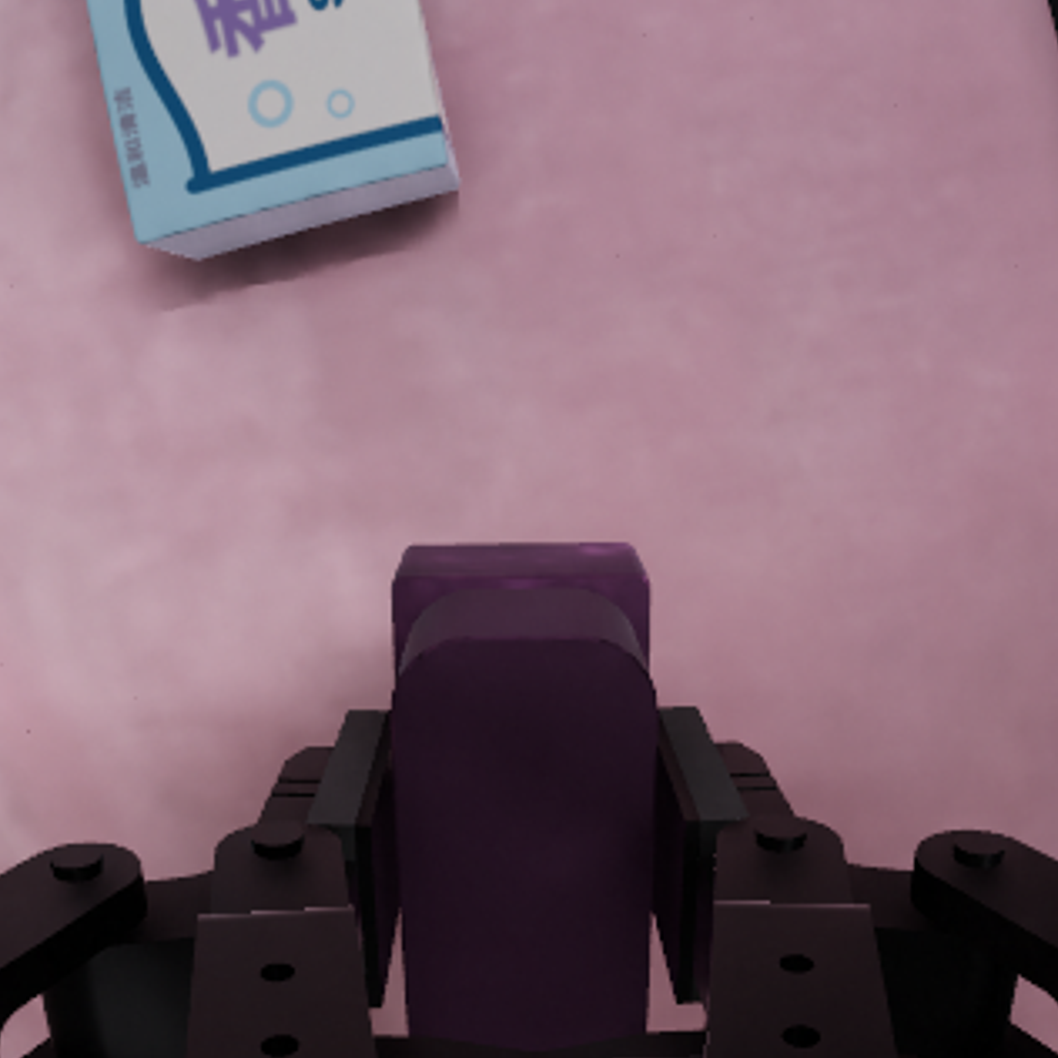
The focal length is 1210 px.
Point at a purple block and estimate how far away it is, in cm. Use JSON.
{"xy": [487, 748], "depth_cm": 12.6}
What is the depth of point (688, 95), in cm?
23.0
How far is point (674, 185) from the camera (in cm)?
23.4
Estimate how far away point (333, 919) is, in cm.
8.6
